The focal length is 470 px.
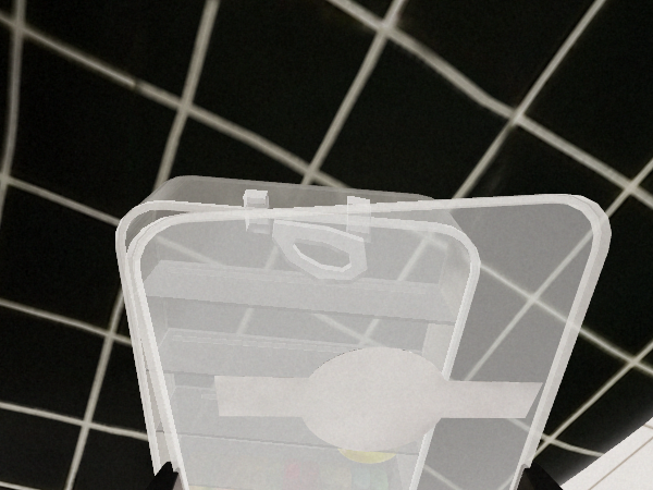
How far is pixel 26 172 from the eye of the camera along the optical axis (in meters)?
0.110

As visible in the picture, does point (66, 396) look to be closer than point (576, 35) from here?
No

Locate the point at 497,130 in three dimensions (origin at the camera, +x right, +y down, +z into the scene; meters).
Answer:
(0.038, -0.025, 0.106)

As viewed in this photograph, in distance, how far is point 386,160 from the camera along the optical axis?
0.365 feet

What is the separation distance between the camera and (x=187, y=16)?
9.4 centimetres

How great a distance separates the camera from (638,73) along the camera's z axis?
0.099 m

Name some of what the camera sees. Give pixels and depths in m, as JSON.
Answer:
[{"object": "clear flat lid", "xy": [384, 325], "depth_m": 0.089}]

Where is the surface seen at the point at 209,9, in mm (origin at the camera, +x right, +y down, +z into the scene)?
(-23, -46, 93)

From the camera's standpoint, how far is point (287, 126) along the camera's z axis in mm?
108

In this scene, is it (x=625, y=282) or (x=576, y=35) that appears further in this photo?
(x=625, y=282)

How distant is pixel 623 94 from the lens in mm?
101

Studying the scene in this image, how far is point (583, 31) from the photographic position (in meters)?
0.095

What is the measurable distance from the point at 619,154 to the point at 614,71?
0.063 ft

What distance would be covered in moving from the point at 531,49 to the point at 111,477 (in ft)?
0.576

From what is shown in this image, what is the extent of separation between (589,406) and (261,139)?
119 millimetres

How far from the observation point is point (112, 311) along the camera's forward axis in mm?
131

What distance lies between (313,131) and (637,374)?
4.35 inches
